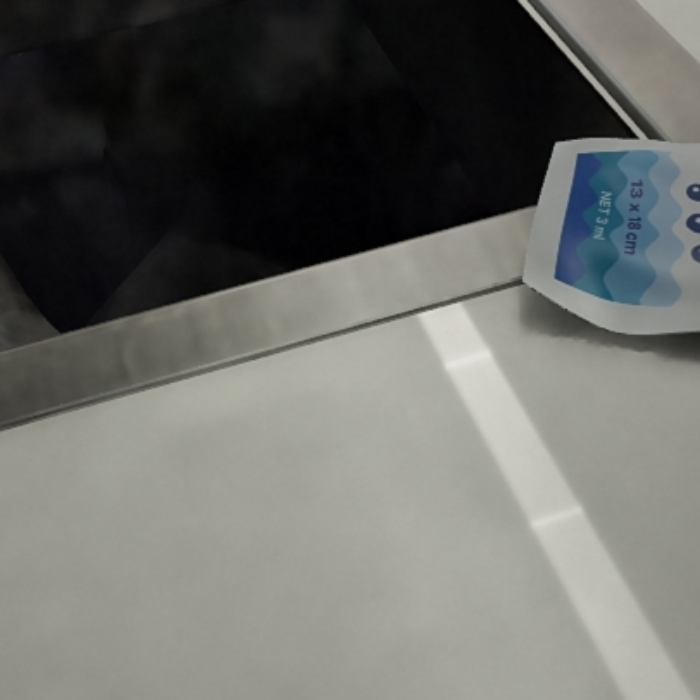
In this image, the depth of the point at (397,442) is roughly 202 mm.
A string stretched from the point at (261,330) to the point at (397,442) would measure 32 mm.
The distance from the camera to the point at (261,330) is 223 mm.
Of the point at (383,549) and the point at (562,262), the one farther from the camera is the point at (562,262).
The distance of the point at (383,549) from the point at (623,188) is about 75 mm.
Ranking the point at (187,497) and the point at (623,188) by depth, the farther comes out as the point at (623,188).
